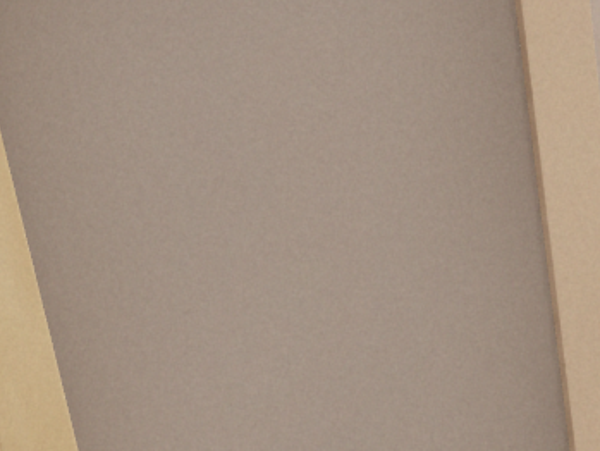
### From the camera, how far is the point at (599, 319) in feet?
4.6 feet

### How far into the scene is the point at (563, 298), counting from the camera in feet?
4.5 feet

### the camera and the point at (556, 203) less than 6 feet apart?
yep

### Roughly how far is the point at (2, 279) from the point at (556, 203) in the actual scene in feet?
0.8 feet

### Report the point-to-point distance between the point at (585, 47) and the point at (563, 298). In feet, please.
0.4 feet

### How far is the point at (9, 317) from where the picture was taken in feet?
4.1 feet

